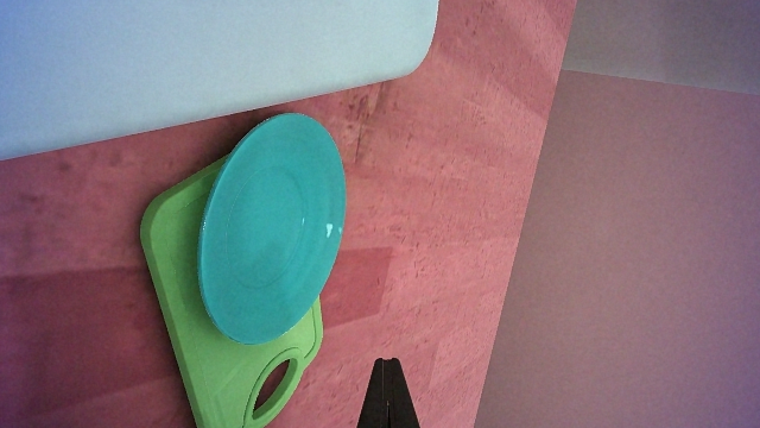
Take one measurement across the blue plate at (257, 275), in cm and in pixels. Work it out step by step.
Physical size ≈ 9.7 cm
Edges: (243, 343), (300, 114)
Size in the image = sqrt((300 - 243)^2 + (343 - 114)^2) = 236 px
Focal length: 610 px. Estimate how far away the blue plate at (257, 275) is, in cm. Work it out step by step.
Distance from the camera = focal length * physical size / size in the image = 610 * 9.7 / 236 = 25.1 cm
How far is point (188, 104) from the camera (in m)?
0.079
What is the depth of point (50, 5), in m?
0.060
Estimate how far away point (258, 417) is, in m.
0.289
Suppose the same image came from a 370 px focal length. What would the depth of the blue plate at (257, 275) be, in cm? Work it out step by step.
Distance from the camera = focal length * physical size / size in the image = 370 * 9.7 / 236 = 15.2 cm
